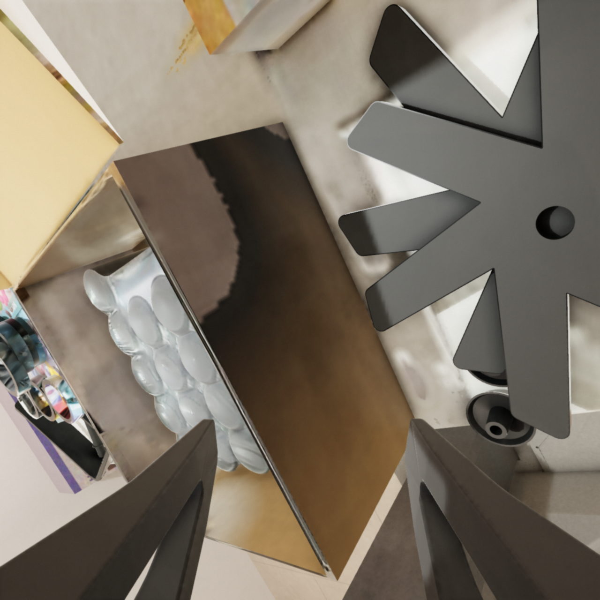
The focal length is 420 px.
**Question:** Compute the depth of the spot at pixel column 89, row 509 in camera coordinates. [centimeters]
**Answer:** around 7 cm

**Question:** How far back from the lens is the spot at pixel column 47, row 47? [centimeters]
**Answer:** around 16 cm

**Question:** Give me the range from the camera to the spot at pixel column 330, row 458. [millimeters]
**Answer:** around 269 mm

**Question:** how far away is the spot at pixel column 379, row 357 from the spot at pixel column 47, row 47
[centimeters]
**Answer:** around 27 cm

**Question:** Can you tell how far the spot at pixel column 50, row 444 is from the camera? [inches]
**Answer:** around 63 in

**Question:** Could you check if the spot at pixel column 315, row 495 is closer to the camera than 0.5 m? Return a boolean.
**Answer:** true

